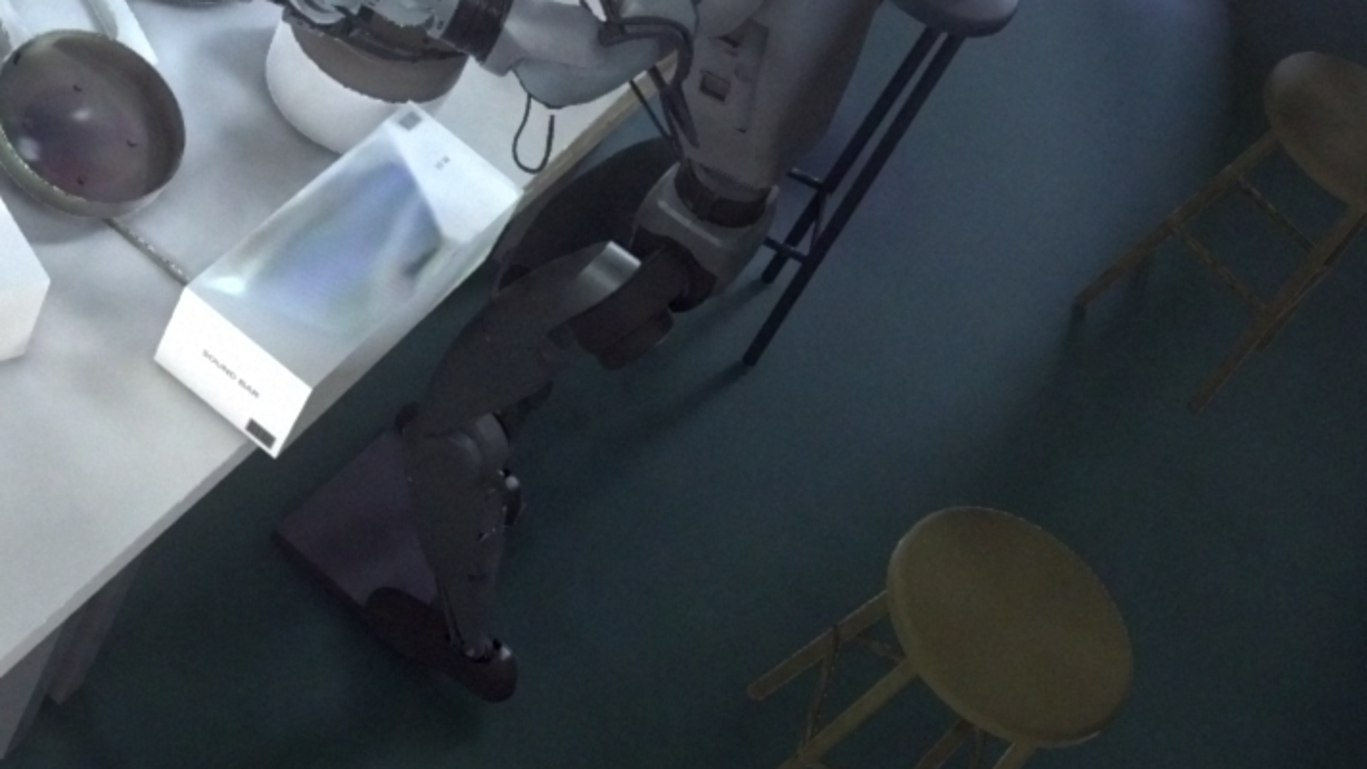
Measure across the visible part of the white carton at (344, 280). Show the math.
Real size: about 15.9 cm
Edge pixels: (278, 210), (400, 339)
Size in pixels = sqrt((400 - 278)^2 + (339 - 210)^2) = 178 px
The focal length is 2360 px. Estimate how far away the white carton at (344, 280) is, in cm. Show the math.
Depth = focal length * real size / size in pixels = 2360 * 15.9 / 178 = 210.8 cm
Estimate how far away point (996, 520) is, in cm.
265.2
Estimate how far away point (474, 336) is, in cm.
240.4
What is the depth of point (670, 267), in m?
2.310
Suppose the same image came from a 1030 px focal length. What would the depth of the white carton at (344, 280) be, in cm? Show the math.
Depth = focal length * real size / size in pixels = 1030 * 15.9 / 178 = 92.0 cm
